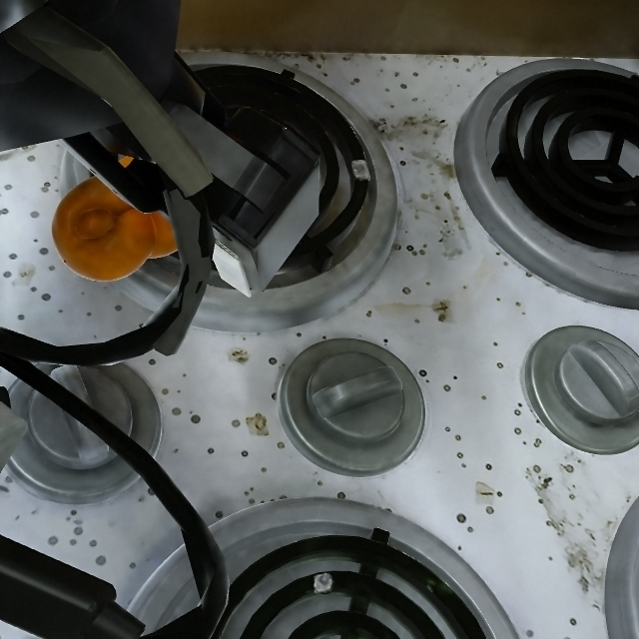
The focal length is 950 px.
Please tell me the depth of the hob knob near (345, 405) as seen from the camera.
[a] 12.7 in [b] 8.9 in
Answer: [a]
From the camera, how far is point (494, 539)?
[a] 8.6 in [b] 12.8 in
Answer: [b]
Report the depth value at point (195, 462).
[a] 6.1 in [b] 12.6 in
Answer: [b]
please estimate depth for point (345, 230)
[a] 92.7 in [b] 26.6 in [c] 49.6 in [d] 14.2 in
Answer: [d]
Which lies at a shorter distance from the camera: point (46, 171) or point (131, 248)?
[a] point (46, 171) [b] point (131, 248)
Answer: [b]
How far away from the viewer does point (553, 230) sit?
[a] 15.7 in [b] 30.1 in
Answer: [a]
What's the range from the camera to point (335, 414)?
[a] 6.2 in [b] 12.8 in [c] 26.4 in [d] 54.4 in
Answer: [b]
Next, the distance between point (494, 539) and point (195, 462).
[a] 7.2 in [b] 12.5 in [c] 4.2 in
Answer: [c]
